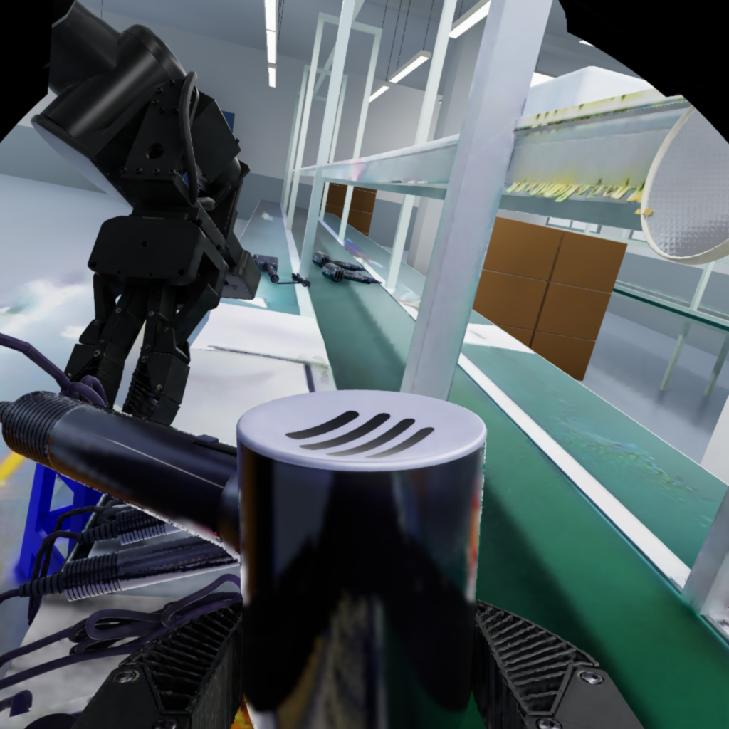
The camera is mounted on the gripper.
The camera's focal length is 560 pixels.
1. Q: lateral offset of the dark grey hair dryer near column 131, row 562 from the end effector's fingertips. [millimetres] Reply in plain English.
199 millimeters left, roughly.
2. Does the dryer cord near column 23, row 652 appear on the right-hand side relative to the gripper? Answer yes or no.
No
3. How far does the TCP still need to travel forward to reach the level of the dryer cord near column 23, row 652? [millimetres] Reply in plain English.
About 223 millimeters along the axis.
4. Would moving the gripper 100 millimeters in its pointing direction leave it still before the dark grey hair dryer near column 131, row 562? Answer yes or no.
Yes
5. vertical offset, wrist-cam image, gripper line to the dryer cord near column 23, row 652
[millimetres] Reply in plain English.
Target offset 121 millimeters down.
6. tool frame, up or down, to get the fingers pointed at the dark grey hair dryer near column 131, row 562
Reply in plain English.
You'd move down.
